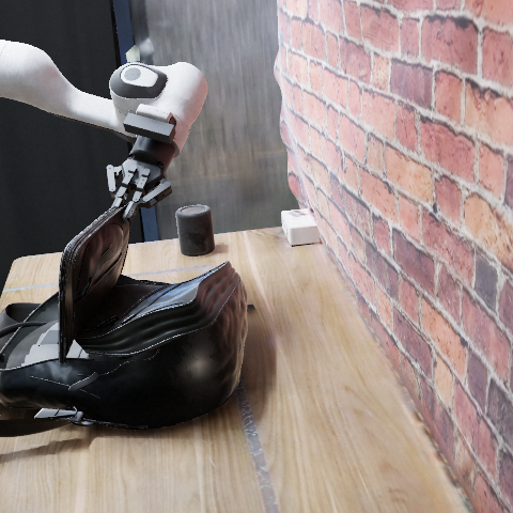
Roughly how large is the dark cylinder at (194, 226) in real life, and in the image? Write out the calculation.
Physical span ~ 12.4 cm
Opposite edges: (192, 205), (198, 256)
Span in pixels = sqrt((198 - 192)**2 + (256 - 205)**2) = 51 px
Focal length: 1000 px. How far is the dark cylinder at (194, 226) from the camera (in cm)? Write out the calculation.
Distance = focal length * physical span / span in pixels = 1000 * 12.4 / 51 = 243.1 cm
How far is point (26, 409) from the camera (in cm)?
168.1
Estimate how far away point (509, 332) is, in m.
1.18
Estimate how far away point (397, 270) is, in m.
1.65
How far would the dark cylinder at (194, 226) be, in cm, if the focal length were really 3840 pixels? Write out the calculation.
Distance = focal length * physical span / span in pixels = 3840 * 12.4 / 51 = 933.6 cm
